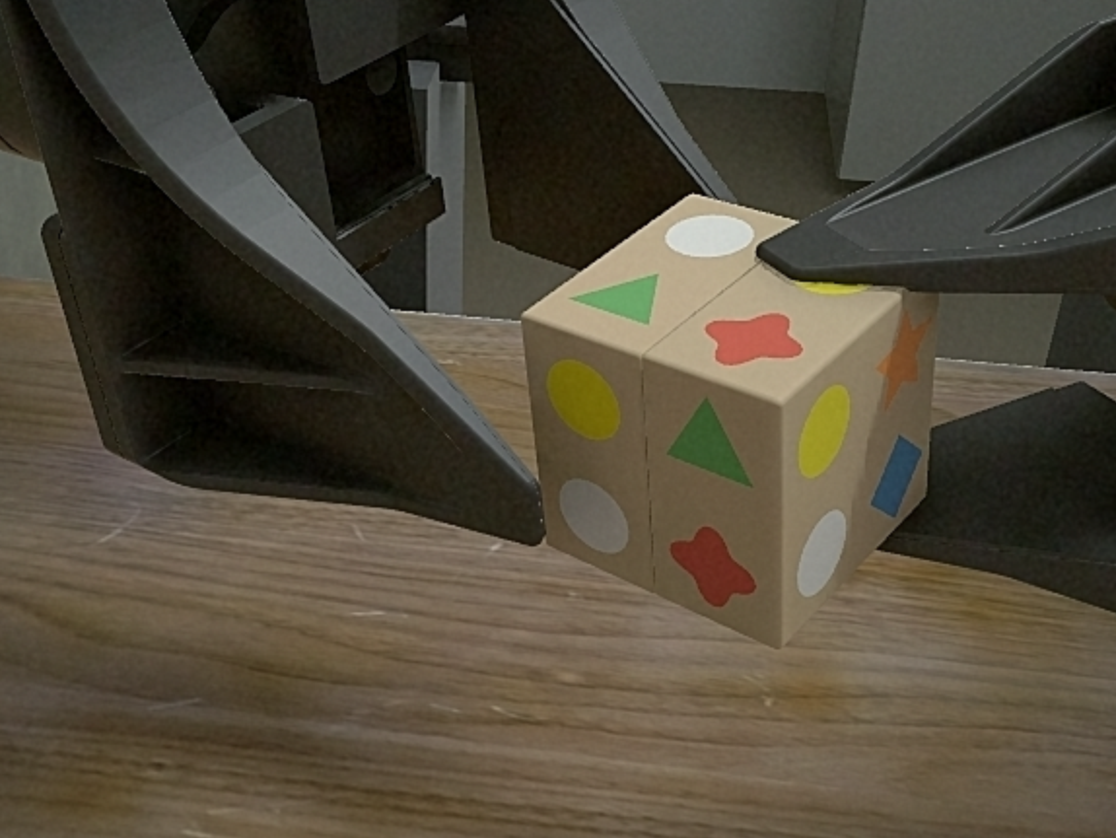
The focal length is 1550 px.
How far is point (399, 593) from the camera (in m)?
0.430
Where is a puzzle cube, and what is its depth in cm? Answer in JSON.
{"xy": [794, 411], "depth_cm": 22.8}
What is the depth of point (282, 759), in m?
0.377
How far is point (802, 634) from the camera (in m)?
0.417
